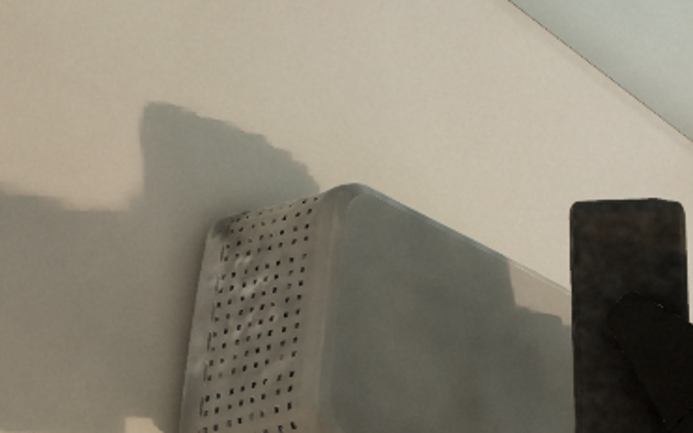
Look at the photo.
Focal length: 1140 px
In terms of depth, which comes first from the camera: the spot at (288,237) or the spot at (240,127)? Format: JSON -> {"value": "spot at (288,237)"}
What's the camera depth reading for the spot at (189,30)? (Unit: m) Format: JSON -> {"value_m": 0.416}
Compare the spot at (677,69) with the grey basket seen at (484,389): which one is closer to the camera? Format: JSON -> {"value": "grey basket seen at (484,389)"}
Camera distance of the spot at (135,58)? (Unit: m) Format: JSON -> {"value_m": 0.395}
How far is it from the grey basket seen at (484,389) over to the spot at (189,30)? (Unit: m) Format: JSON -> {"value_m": 0.166}
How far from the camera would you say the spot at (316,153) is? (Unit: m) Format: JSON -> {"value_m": 0.445}
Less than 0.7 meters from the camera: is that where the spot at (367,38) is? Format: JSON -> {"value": true}
